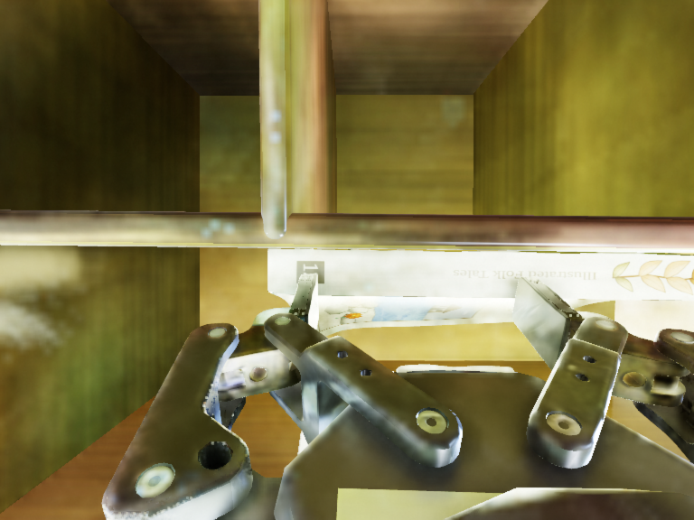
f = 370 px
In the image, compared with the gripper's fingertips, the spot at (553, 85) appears higher.
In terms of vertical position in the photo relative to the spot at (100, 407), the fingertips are further up.
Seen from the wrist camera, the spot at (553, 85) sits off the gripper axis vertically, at 3.5 inches up.
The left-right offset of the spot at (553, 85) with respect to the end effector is 3.0 inches right.
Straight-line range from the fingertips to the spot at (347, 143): 7.2 inches.
